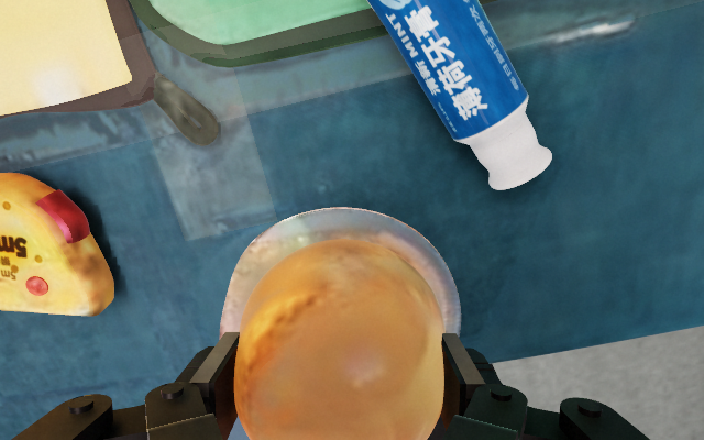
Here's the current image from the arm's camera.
Question: gripper has to go right for the toothpaste tube @ [471, 66]? Yes or no?
Answer: yes

Question: In its own camera frame, must the tool tip rise or drop to point straight at the green towel @ [300, 48]?
Answer: up

Question: Is the green towel @ [300, 48] on the gripper's right or left side?
Answer: left

Question: How far forward along the gripper's pointing direction does the toothpaste tube @ [471, 66] sit relative to the gripper's fingertips (centimeters)?
Answer: roughly 4.1 cm

Question: Does the TCP fall short of the green towel @ [300, 48] after 3.5 cm along its heading? Yes or no?
Answer: yes

